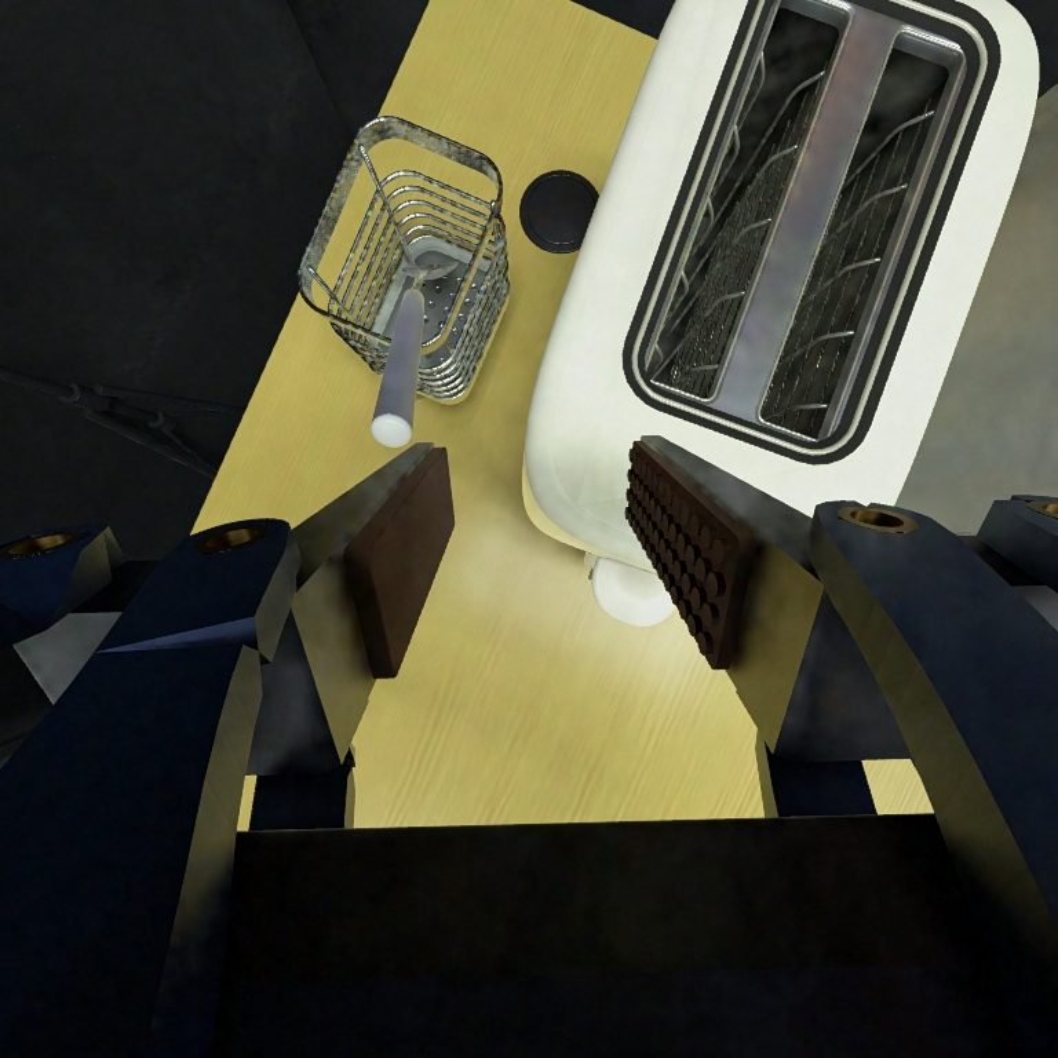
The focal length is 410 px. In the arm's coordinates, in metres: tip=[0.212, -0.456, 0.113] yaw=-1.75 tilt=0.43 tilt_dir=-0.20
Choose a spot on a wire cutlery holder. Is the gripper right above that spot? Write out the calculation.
Wire cutlery holder: at (455, 338)
Spot straight below the gripper: (535, 496)
Offset right in the image ≈ -0.050 m
Offset up in the image ≈ 0.123 m
Image right, in the arm's axes = (cos(yaw), sin(yaw)) = (cos(-1.75), sin(-1.75)) = (-0.178, -0.984)
Image up, in the arm's axes = (-sin(yaw), cos(yaw)) = (0.984, -0.178)
Move = offset right * image right + offset up * image up = -0.050 * (-0.178, -0.984) + 0.123 * (0.984, -0.178) = (0.130, 0.027) m
New position = tip + move = (0.212, -0.456) + (0.130, 0.027) = (0.342, -0.429) m
Length of the move = sqrt(0.130^2 + 0.027^2) = 0.133 m
Lined up (within 0.02 m)? 0.133 >= 0.02, so no
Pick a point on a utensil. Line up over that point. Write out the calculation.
Utensil: at (401, 391)
Spot straight below the gripper: (535, 496)
Offset right in the image ≈ -0.049 m
Offset up in the image ≈ 0.041 m
Image right, in the arm's axes = (cos(yaw), sin(yaw)) = (cos(-1.75), sin(-1.75)) = (-0.178, -0.984)
Image up, in the arm's axes = (-sin(yaw), cos(yaw)) = (0.984, -0.178)
Move = offset right * image right + offset up * image up = -0.049 * (-0.178, -0.984) + 0.041 * (0.984, -0.178) = (0.049, 0.041) m
New position = tip + move = (0.212, -0.456) + (0.049, 0.041) = (0.261, -0.415) m
Length of the move = sqrt(0.049^2 + 0.041^2) = 0.064 m
Lined up before moving (within 0.02 m)? 0.064 >= 0.02, so no
